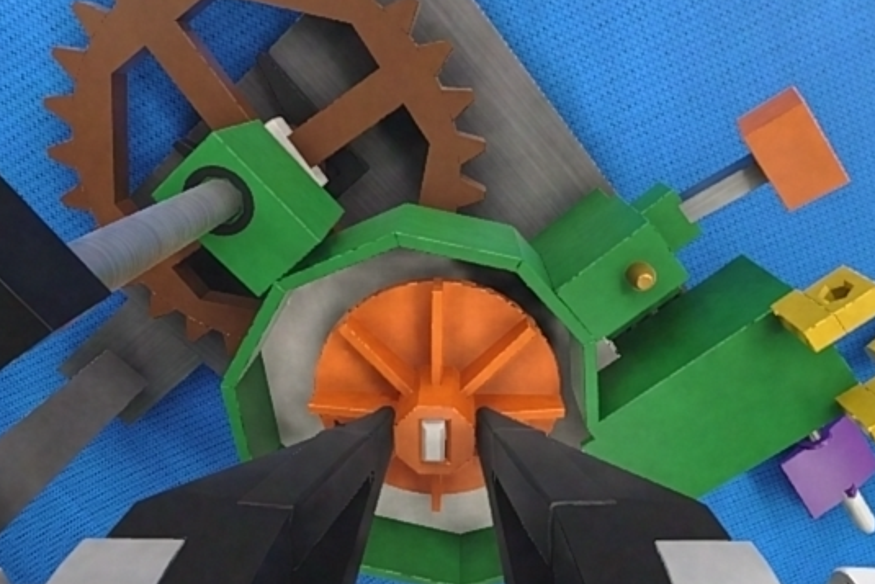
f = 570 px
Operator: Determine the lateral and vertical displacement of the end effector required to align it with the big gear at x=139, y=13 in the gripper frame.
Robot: The alignment correction needed for the big gear at x=139, y=13 in gripper coordinates is 3 inches to the left and 4 inches up.
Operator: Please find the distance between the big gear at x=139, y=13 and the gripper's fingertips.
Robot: That's about 6 inches.
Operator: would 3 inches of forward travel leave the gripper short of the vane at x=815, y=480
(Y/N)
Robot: N
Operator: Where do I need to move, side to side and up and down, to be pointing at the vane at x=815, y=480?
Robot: 6 inches to the right and 3 inches down should do it.
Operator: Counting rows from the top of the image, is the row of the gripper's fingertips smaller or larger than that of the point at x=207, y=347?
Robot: The row number is larger for the gripper's fingertips.
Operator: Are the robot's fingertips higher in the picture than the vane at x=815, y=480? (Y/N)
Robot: Y.
